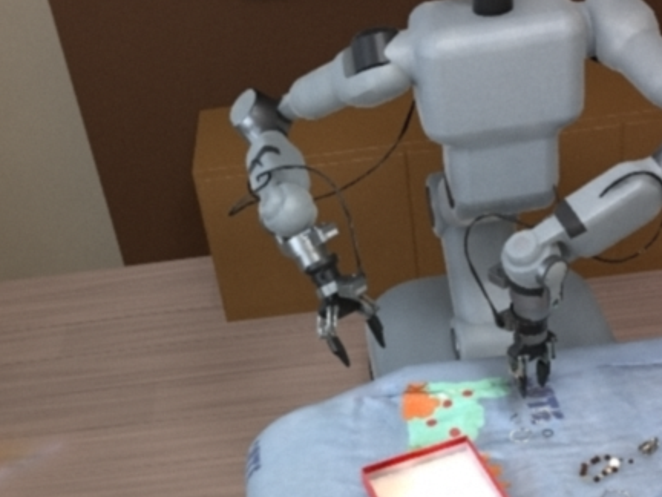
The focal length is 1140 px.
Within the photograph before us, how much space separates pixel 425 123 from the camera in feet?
6.935

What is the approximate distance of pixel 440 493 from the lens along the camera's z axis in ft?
6.573

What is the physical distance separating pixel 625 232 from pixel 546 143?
1.060 feet

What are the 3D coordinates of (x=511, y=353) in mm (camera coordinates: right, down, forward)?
(314, 183, 2010)

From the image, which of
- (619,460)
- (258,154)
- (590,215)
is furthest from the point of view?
(258,154)

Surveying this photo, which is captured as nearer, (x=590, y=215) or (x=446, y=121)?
(x=590, y=215)

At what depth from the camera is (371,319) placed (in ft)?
6.808

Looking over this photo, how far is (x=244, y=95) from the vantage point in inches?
92.00

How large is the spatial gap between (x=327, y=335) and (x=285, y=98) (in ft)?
1.795

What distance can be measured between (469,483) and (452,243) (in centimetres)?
76.7

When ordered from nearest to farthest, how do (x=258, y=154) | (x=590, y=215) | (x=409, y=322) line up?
1. (x=590, y=215)
2. (x=258, y=154)
3. (x=409, y=322)

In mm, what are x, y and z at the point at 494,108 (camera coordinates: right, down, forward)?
(293, -252, 2077)

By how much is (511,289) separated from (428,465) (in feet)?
1.202

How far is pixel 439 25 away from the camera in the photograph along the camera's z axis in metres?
2.037

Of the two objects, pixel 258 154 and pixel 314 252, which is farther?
pixel 258 154

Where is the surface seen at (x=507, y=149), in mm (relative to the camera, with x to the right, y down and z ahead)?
(329, -184, 2151)

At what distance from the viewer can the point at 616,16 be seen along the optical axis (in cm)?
201.5

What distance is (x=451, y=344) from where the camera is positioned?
273.2cm

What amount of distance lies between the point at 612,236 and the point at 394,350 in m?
0.954

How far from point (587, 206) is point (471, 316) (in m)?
0.803

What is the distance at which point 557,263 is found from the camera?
1.862 meters

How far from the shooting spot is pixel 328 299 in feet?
6.660
